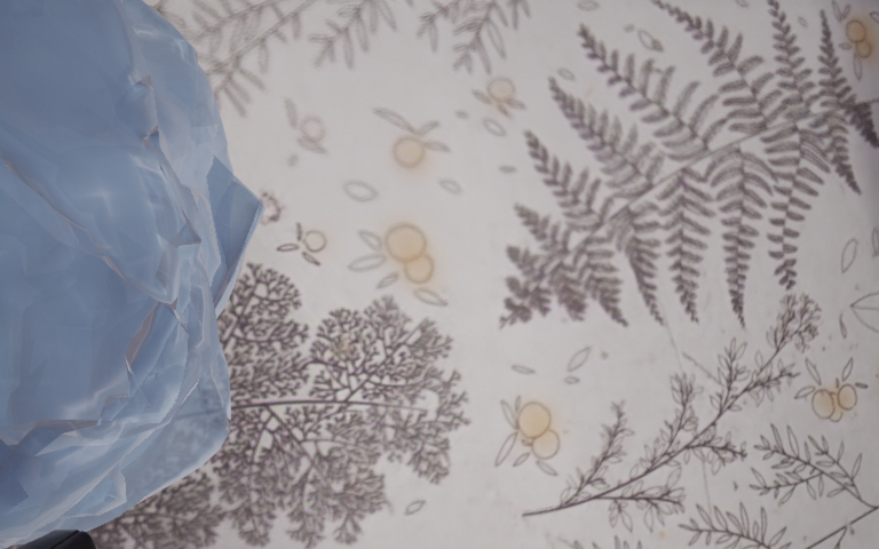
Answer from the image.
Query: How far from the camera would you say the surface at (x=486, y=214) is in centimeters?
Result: 27.2 cm
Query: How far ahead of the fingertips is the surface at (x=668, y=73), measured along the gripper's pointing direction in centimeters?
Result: 18.7 cm
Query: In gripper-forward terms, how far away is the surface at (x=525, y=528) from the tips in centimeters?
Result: 7.6 cm
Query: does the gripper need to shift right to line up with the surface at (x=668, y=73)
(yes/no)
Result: Yes
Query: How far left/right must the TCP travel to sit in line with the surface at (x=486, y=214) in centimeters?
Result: Right 1.4 cm
